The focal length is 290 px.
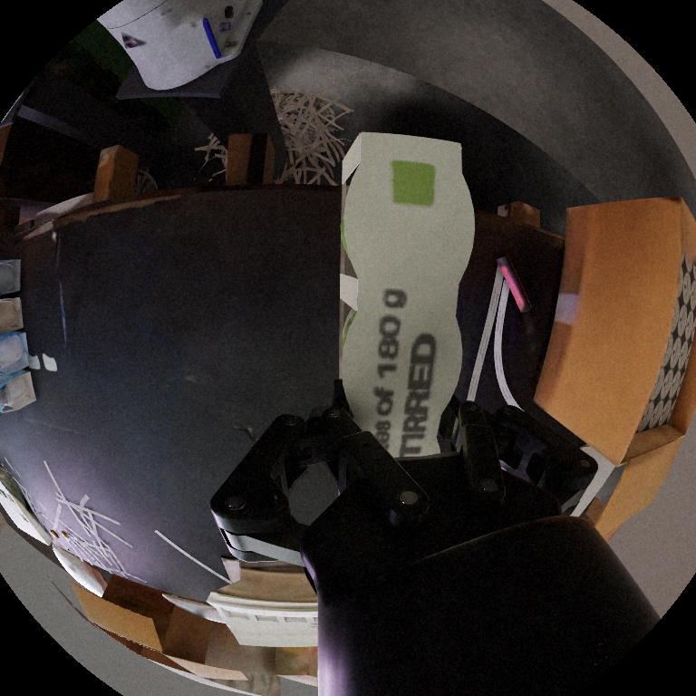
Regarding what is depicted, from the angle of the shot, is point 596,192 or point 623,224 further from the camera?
point 596,192

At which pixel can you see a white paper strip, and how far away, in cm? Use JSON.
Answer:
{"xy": [498, 344], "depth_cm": 36.9}

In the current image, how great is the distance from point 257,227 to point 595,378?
1.552 feet

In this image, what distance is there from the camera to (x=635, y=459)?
0.680 ft

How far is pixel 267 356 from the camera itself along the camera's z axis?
0.347 m

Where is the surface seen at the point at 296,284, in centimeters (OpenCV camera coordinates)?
(-6.0, -7.5, 32.7)

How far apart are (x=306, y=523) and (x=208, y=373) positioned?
1.011ft

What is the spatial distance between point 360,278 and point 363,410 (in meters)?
0.061

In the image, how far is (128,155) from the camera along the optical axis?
31.8 cm

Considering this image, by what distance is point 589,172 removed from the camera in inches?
39.69

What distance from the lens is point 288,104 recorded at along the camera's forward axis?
75.1 centimetres

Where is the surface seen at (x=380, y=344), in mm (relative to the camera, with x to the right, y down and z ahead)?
(14, -1, 123)

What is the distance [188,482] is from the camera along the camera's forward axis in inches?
15.44

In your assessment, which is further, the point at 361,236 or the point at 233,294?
the point at 233,294

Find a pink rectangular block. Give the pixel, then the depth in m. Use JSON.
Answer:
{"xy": [510, 275], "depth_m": 0.331}

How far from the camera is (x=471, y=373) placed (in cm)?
38.0

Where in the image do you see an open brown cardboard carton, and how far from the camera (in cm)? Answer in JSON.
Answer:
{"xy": [629, 311], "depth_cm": 22.5}

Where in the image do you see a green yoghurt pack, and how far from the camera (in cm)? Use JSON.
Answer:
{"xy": [399, 188], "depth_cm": 10.2}

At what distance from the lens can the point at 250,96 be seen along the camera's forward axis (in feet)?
1.228

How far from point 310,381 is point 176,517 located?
0.408 metres

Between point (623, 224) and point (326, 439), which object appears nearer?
point (326, 439)
